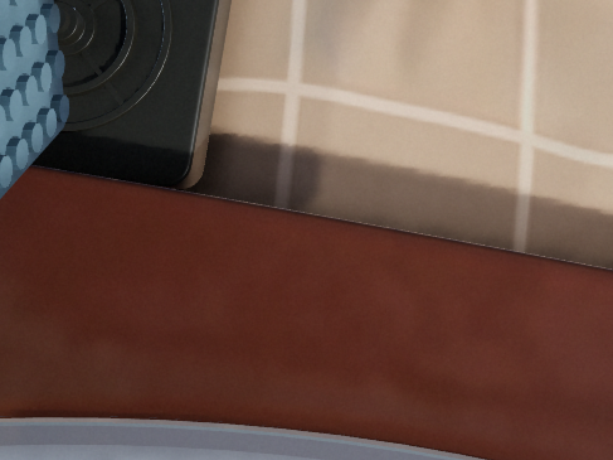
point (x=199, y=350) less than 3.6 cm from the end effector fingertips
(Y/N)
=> N
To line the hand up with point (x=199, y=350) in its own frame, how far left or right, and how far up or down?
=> left by 3.5 cm, then down by 6.4 cm
